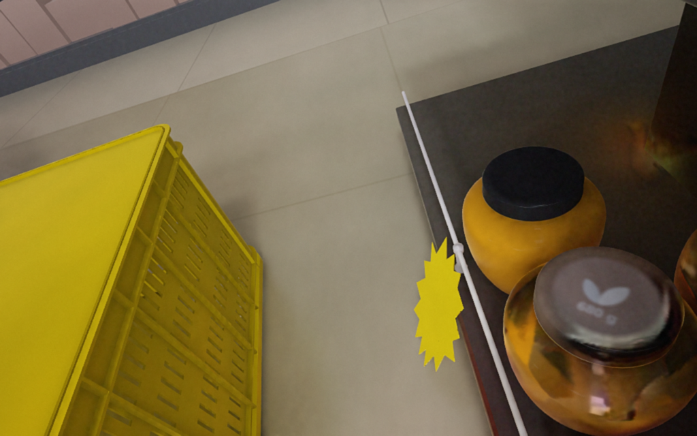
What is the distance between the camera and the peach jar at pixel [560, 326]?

around 10.0 in

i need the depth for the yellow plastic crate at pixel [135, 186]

around 17.5 in

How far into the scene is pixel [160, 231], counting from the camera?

around 17.2 in

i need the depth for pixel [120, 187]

around 17.8 in

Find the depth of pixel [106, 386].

around 11.6 in

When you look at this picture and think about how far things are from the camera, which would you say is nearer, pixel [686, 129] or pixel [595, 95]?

pixel [686, 129]

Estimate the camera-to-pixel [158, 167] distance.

around 18.7 in

